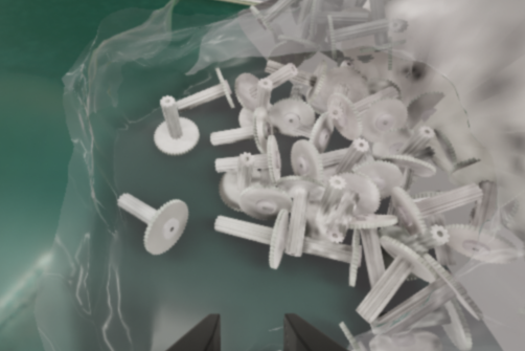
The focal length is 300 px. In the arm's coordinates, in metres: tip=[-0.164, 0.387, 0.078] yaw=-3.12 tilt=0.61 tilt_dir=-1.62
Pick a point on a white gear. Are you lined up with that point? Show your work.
White gear: at (160, 231)
Spot straight below the gripper: (244, 337)
Error right in the image: about -0.030 m
Error up in the image: about 0.032 m
Image right, in the arm's axes = (cos(yaw), sin(yaw)) = (cos(-3.12), sin(-3.12)) = (-1.000, -0.022)
Image up, in the arm's axes = (-sin(yaw), cos(yaw)) = (0.022, -1.000)
Move = error right * image right + error up * image up = -0.030 * (-1.000, -0.022) + 0.032 * (0.022, -1.000) = (0.031, -0.031) m
Goal = tip + move = (-0.164, 0.387) + (0.031, -0.031) = (-0.133, 0.356) m
Distance to move = sqrt(0.031^2 + (-0.031)^2) = 0.044 m
Lined up (within 0.02 m)? 0.044 >= 0.02, so no
